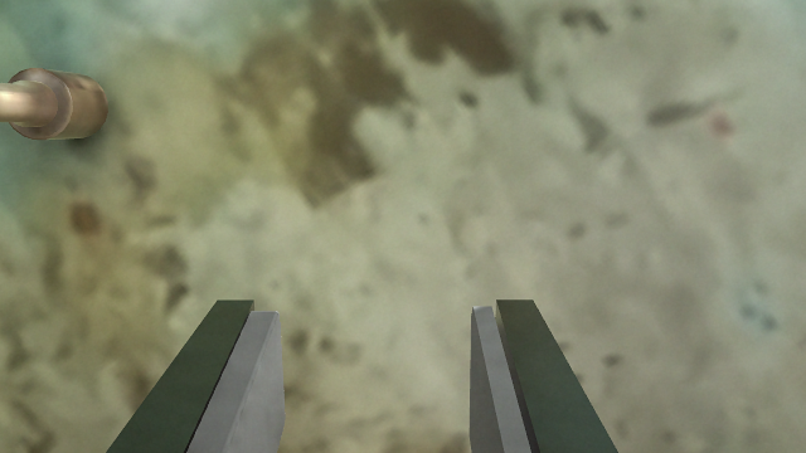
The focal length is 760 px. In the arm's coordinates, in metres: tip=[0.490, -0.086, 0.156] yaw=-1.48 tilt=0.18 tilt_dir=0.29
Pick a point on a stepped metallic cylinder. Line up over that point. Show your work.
Stepped metallic cylinder: pixel (52, 98)
Where the gripper would land: (402, 247)
Gap right in the image ~ -0.065 m
Gap up in the image ~ 0.031 m
Image right, in the arm's axes = (cos(yaw), sin(yaw)) = (cos(-1.48), sin(-1.48)) = (0.091, -0.996)
Image up, in the arm's axes = (-sin(yaw), cos(yaw)) = (0.996, 0.091)
Move = gap right * image right + gap up * image up = -0.065 * (0.091, -0.996) + 0.031 * (0.996, 0.091) = (0.025, 0.068) m
Goal = tip + move = (0.490, -0.086) + (0.025, 0.068) = (0.515, -0.018) m
Distance to move = sqrt(0.025**2 + 0.068**2) = 0.072 m
Lined up before the move (within 0.02 m)? 0.072 >= 0.02, so no
